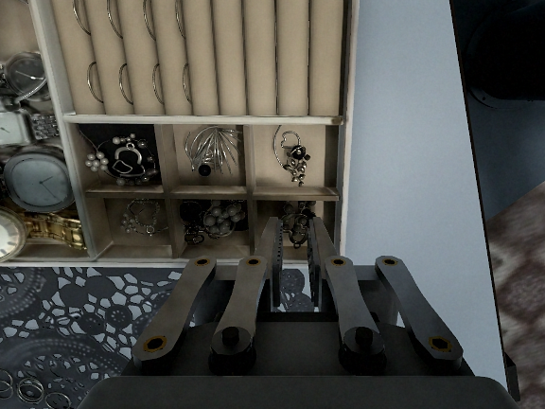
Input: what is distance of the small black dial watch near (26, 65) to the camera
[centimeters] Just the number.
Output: 17.6
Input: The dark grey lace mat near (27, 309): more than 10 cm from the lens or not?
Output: yes
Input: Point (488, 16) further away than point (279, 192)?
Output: yes
